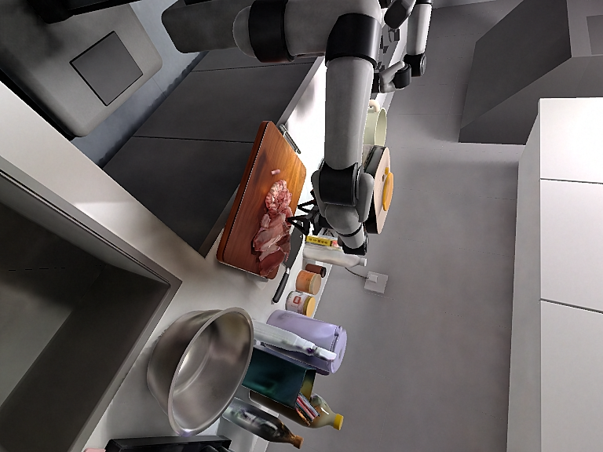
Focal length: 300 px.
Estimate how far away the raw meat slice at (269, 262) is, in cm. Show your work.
Real size: about 8.9 cm
Opposite edges: (260, 271), (282, 251)
Size in pixels = sqrt((282 - 260)^2 + (271 - 251)^2) = 30 px
Depth = focal length * real size / size in pixels = 300 * 8.9 / 30 = 89.0 cm
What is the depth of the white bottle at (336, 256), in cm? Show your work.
Real size: about 22.7 cm
Opposite edges: (303, 249), (360, 262)
Size in pixels = sqrt((360 - 303)^2 + (262 - 249)^2) = 58 px
Depth = focal length * real size / size in pixels = 300 * 22.7 / 58 = 117.4 cm
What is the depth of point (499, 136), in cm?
153.8
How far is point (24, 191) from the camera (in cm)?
38.8
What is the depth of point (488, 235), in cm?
131.3
